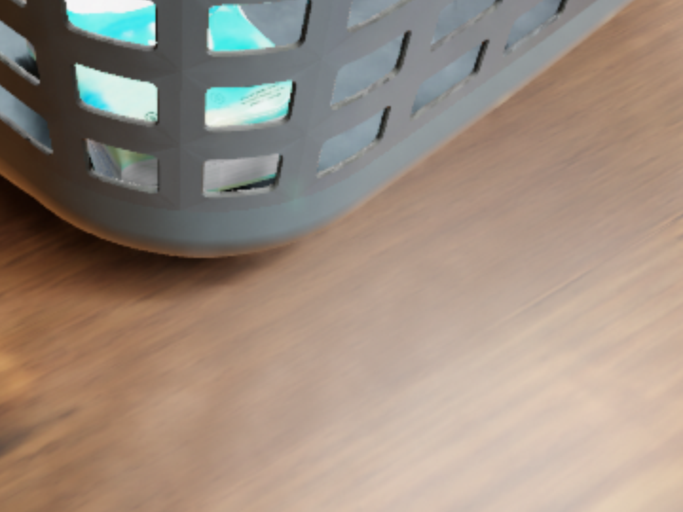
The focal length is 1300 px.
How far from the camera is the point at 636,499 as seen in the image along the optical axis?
0.982 ft

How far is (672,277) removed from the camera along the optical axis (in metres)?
0.345

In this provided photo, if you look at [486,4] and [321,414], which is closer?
[321,414]

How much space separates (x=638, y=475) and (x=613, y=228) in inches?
3.04

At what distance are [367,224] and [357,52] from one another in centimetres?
9.3

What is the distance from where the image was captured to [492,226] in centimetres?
35.1

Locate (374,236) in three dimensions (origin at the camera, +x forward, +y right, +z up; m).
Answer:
(0.345, 0.009, 0.005)

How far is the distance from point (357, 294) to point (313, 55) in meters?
0.092

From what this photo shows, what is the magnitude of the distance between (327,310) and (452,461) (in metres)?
0.051

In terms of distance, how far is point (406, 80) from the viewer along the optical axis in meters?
0.287

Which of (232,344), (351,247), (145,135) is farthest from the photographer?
(351,247)

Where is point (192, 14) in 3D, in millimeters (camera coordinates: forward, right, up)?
(236, -27, 44)

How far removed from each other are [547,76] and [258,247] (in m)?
0.133

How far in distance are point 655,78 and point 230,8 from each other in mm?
144

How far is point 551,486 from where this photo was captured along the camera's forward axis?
299mm

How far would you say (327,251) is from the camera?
340 millimetres

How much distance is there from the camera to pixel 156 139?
266mm

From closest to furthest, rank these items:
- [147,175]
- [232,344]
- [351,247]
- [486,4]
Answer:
1. [147,175]
2. [232,344]
3. [351,247]
4. [486,4]

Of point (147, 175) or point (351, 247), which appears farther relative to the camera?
point (351, 247)

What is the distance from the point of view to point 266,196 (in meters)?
0.286

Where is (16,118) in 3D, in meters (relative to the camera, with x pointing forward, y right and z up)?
(0.322, -0.082, 0.034)

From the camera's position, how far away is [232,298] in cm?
32.6

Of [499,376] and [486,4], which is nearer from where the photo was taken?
[499,376]
